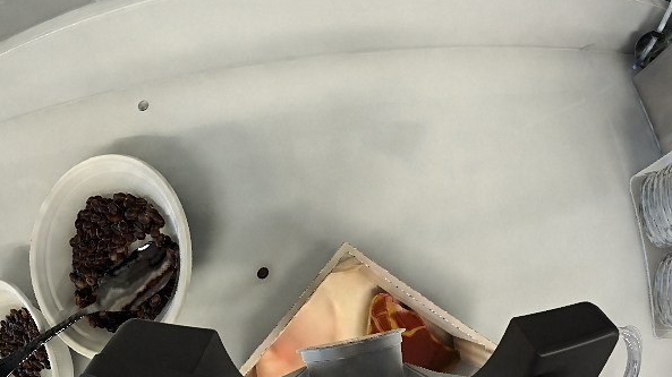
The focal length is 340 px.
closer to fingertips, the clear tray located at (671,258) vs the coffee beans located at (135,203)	The coffee beans
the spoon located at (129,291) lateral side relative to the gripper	Left
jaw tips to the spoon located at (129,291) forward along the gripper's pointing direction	7cm
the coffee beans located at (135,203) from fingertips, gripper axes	17cm to the left, then 4cm up, then 12cm forward
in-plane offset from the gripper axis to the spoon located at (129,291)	17cm to the left, then 2cm down
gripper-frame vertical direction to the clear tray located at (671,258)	Down
